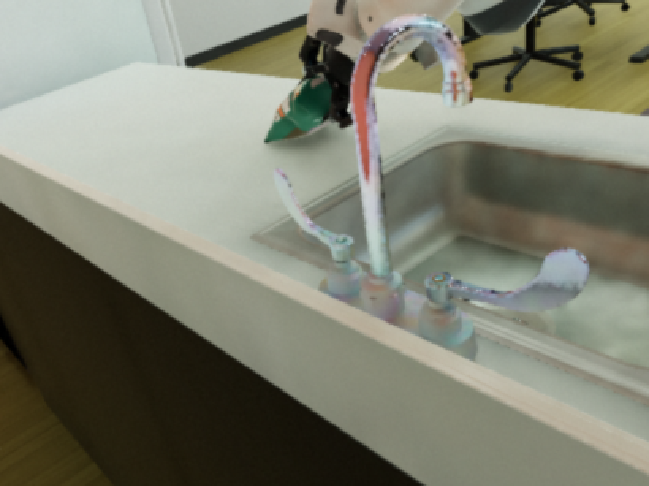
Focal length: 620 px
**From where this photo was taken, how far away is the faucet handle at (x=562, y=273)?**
about 40.6 cm

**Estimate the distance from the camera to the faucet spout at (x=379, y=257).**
about 48.6 cm

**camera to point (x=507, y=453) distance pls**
about 32.0 cm

